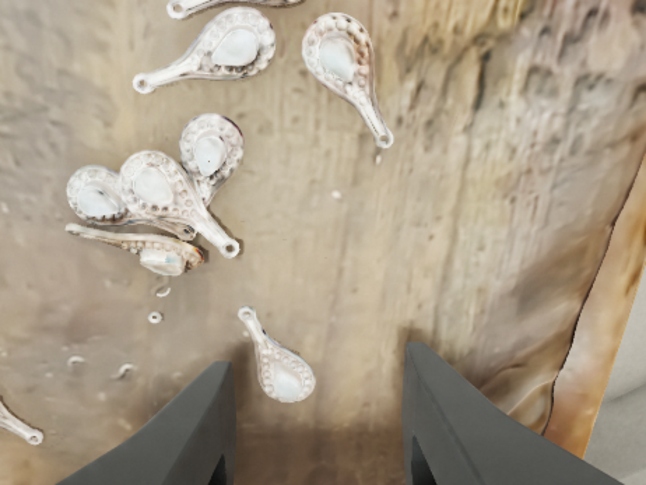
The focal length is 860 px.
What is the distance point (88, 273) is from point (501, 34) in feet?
0.26

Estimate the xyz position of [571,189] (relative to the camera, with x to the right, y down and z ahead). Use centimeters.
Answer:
(4.2, -0.9, 14.6)

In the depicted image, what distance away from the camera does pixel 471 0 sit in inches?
5.12

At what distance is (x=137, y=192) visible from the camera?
0.14 m

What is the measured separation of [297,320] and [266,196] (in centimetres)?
2.6

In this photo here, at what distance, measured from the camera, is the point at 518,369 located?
0.17 m

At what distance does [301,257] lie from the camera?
0.15 m

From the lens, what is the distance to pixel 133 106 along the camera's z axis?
0.14 m

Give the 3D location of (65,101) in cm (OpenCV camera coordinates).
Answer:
(-4.1, -2.2, 13.6)

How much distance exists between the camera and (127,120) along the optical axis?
5.43 inches

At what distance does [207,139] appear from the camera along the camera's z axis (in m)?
0.14

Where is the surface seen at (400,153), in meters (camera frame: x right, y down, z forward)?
(0.013, -0.015, 0.141)

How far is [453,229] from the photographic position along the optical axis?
14.8cm

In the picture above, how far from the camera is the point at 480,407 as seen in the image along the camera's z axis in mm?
97
